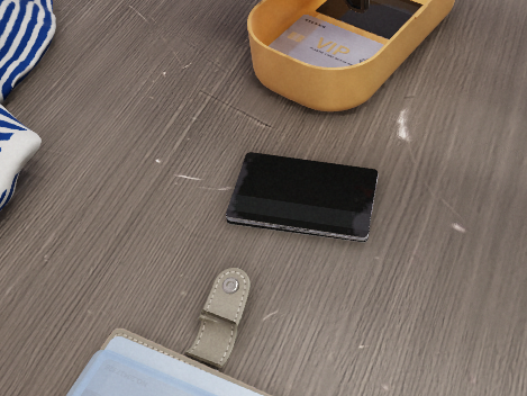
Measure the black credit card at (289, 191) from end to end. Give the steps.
Real size ≈ 8.5 cm
Endpoints: (236, 183), (372, 204)
Size in the image = √((372 - 236)² + (204 - 183)²) = 138 px
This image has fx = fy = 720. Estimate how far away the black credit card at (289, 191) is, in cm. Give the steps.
Distance from the camera = focal length × real size / size in the image = 720 × 8.5 / 138 = 44.3 cm
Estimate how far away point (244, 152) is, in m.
0.475
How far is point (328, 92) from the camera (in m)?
0.479
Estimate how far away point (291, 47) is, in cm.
53.3
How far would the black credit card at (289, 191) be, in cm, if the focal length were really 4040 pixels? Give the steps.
Distance from the camera = focal length × real size / size in the image = 4040 × 8.5 / 138 = 248.8 cm
